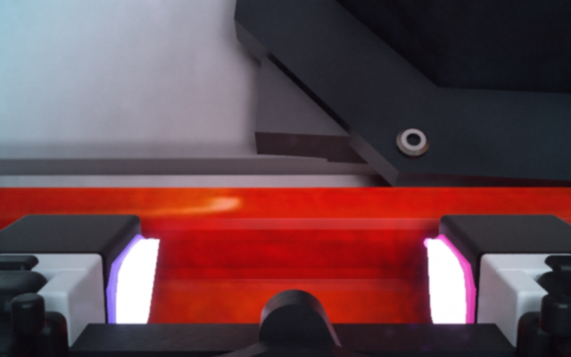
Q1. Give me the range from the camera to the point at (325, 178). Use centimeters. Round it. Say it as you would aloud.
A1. Eighteen centimetres.

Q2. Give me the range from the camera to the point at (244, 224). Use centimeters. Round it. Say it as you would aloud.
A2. Fifteen centimetres.

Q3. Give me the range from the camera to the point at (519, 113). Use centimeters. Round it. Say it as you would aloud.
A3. Sixteen centimetres.

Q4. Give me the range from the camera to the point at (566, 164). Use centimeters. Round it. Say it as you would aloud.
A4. Sixteen centimetres.

